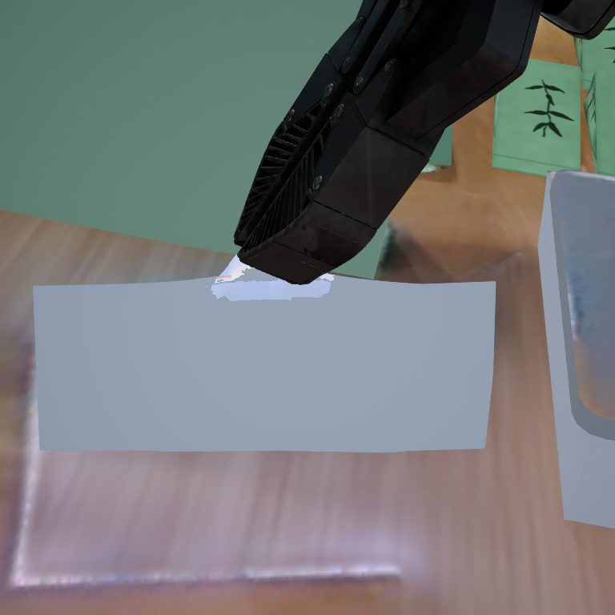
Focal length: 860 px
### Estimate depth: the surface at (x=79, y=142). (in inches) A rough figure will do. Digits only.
17

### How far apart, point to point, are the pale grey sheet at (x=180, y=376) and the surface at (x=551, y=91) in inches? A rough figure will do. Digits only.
16

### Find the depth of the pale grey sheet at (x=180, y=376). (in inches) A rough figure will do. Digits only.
12

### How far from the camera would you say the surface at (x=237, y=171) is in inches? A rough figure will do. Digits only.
16

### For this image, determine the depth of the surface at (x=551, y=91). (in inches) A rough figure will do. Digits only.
24

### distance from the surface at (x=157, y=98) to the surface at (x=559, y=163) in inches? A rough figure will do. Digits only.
11

